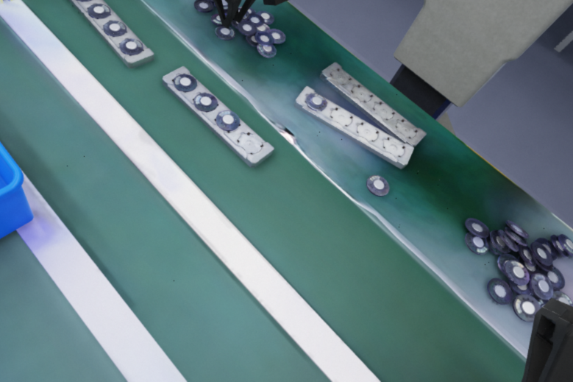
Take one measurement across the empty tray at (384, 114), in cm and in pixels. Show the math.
Actual size ≈ 21.2 cm
Opposite edges: (325, 68), (419, 142)
Size in the image = sqrt((419 - 325)^2 + (142 - 68)^2) = 120 px
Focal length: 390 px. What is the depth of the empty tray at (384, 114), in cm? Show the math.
Distance from the camera = focal length * actual size / size in the image = 390 * 21.2 / 120 = 68.9 cm
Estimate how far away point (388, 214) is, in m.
0.59
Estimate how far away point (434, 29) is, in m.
0.68
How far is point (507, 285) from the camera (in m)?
0.56
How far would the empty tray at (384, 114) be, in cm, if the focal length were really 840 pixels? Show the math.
Distance from the camera = focal length * actual size / size in the image = 840 * 21.2 / 120 = 148.4 cm
